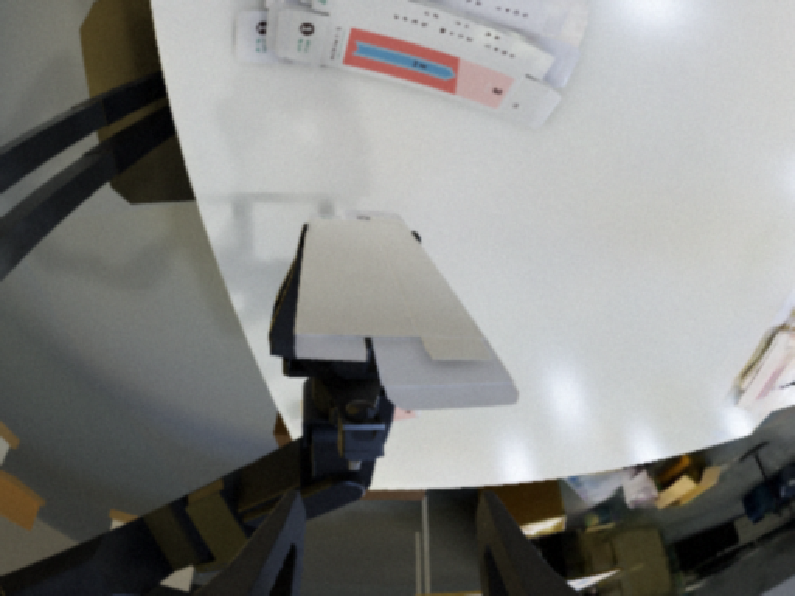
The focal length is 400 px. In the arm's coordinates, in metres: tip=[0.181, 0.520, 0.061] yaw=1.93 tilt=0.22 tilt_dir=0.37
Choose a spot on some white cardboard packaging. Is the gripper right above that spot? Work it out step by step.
White cardboard packaging: at (249, 48)
Where the gripper would land: (392, 317)
Error right in the image ≈ -0.124 m
Error up in the image ≈ 0.098 m
Image right, in the arm's axes = (cos(yaw), sin(yaw)) = (cos(1.93), sin(1.93)) = (-0.352, 0.936)
Image up, in the arm's axes = (-sin(yaw), cos(yaw)) = (-0.936, -0.352)
Move = error right · image right + error up · image up = -0.124 · (-0.352, 0.936) + 0.098 · (-0.936, -0.352) = (-0.048, -0.151) m
New position = tip + move = (0.181, 0.520) + (-0.048, -0.151) = (0.133, 0.369) m
Distance to move = √((-0.048)² + (-0.151)²) = 0.158 m
Lined up (within 0.02 m)? 0.158 ≥ 0.02, so no
